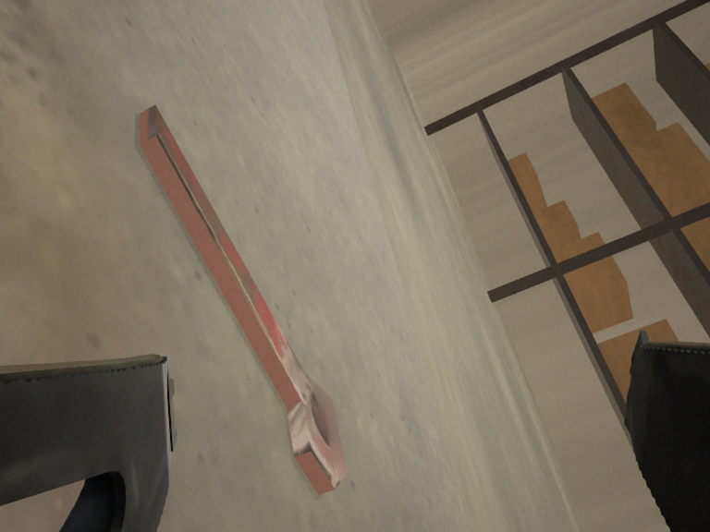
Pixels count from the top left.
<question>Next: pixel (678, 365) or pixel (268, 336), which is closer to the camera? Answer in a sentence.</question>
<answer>Pixel (678, 365) is the nearer one.</answer>
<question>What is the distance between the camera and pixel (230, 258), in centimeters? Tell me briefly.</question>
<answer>Maybe 38.2 cm.</answer>
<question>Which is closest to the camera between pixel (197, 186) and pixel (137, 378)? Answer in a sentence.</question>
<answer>Pixel (137, 378) is closest.</answer>
